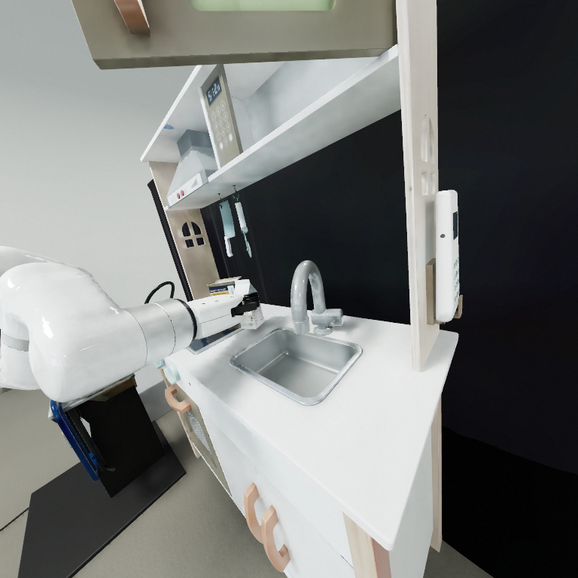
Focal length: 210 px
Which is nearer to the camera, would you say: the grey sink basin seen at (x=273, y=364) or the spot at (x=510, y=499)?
The grey sink basin seen at (x=273, y=364).
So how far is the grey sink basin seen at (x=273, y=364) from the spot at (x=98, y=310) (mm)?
291 millimetres.
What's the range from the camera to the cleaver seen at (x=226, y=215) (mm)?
550 millimetres.
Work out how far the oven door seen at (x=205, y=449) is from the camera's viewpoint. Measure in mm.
611 millimetres.
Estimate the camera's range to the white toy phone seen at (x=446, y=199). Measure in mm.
215 millimetres.
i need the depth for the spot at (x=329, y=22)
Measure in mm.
169 millimetres.
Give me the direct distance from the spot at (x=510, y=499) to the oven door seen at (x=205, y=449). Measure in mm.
757 millimetres.
